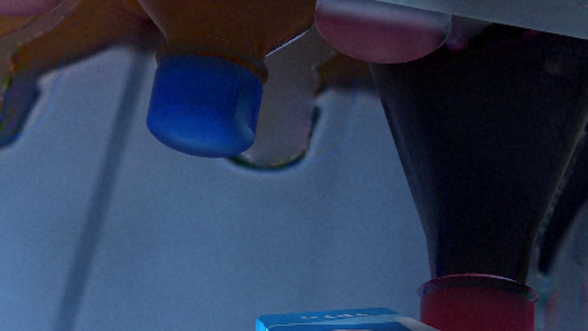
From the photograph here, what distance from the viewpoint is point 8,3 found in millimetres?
219

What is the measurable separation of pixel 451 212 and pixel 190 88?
0.259 feet

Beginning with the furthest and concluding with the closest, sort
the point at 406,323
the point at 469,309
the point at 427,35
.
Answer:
the point at 469,309 → the point at 427,35 → the point at 406,323

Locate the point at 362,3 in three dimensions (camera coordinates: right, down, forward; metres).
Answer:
(0.015, -0.034, 0.203)

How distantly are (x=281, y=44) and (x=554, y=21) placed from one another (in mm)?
189

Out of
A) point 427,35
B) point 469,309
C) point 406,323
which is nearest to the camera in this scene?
point 406,323

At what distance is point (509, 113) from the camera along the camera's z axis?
0.839 feet

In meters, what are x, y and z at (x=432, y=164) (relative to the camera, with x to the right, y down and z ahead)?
(0.038, 0.000, 0.262)

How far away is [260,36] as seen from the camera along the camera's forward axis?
0.282 meters

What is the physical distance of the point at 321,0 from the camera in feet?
0.682

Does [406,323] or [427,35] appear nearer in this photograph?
[406,323]

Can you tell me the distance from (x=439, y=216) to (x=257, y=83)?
0.065 meters

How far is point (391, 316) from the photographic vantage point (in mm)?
153

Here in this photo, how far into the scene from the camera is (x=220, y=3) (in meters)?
0.275

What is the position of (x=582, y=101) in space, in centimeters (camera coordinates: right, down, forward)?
(8.1, -1.8, 26.8)

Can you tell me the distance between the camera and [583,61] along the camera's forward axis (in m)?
0.265

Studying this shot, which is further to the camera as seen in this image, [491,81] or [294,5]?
[294,5]

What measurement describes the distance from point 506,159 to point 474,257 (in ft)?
0.092

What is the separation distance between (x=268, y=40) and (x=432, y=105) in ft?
0.182

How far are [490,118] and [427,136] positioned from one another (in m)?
0.018

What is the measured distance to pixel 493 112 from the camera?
25.6 centimetres

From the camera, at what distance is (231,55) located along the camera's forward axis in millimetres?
274
